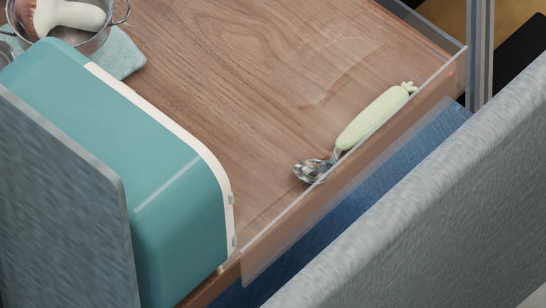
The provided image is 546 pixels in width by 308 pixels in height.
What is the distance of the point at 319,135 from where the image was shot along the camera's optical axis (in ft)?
9.111

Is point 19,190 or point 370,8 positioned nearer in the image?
point 19,190

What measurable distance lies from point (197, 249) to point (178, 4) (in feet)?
1.110

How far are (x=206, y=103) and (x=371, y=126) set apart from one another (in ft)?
0.509

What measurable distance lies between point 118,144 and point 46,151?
0.307 feet

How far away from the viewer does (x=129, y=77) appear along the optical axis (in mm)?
2825

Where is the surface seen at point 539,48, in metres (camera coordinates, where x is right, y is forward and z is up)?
(0.296, 3.436, 0.117)

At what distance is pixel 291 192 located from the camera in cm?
274.2

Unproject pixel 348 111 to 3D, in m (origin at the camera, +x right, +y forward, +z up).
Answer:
(0.068, 2.792, 0.038)

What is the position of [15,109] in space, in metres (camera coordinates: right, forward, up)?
(-0.208, 2.500, 0.036)

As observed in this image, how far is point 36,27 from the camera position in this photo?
2.778m

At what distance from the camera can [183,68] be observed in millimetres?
2829

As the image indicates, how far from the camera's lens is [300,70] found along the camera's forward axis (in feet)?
9.259

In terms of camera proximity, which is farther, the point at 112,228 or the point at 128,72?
the point at 128,72

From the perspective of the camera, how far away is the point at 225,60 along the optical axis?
2.833 m

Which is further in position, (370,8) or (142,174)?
(370,8)

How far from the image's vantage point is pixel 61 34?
280.7 centimetres

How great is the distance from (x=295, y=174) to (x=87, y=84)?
223 mm

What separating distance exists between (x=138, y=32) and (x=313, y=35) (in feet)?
0.528

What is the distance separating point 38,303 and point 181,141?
25.6 cm

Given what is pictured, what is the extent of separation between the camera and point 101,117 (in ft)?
8.533
